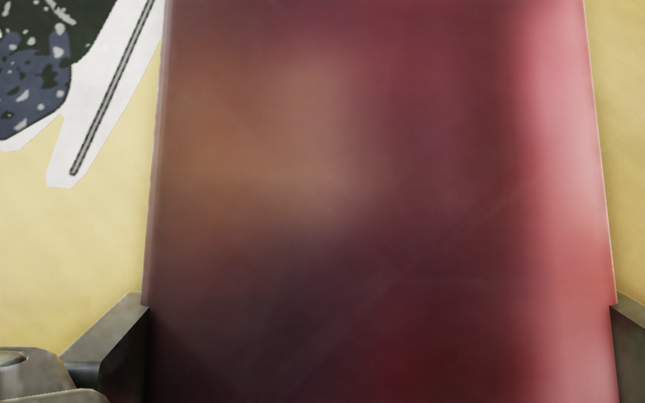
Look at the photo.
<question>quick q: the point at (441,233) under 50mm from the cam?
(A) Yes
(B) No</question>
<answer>B</answer>
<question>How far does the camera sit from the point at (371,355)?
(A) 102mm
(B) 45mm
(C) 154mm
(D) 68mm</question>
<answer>A</answer>
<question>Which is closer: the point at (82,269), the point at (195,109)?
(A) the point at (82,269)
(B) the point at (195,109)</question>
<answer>B</answer>
